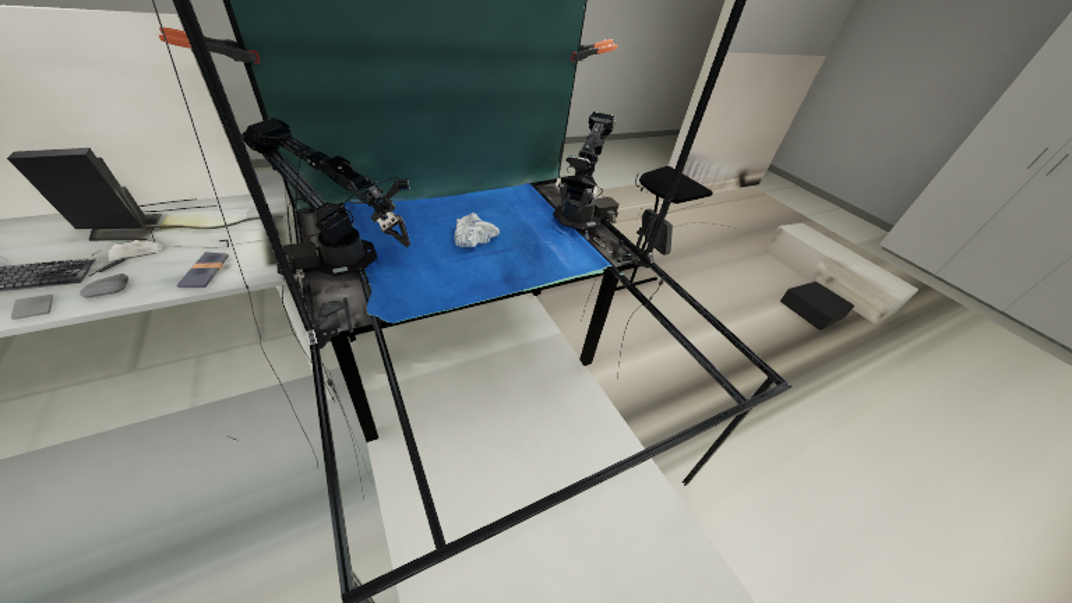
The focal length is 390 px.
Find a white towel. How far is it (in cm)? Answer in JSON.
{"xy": [468, 236], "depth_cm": 150.2}
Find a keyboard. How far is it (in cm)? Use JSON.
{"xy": [45, 272], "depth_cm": 118.1}
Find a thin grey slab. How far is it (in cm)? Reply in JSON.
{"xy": [27, 310], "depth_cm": 108.2}
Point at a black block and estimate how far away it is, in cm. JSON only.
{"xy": [797, 298], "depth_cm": 259.2}
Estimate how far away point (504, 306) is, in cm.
237.3
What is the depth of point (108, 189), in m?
1.26
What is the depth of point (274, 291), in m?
2.25
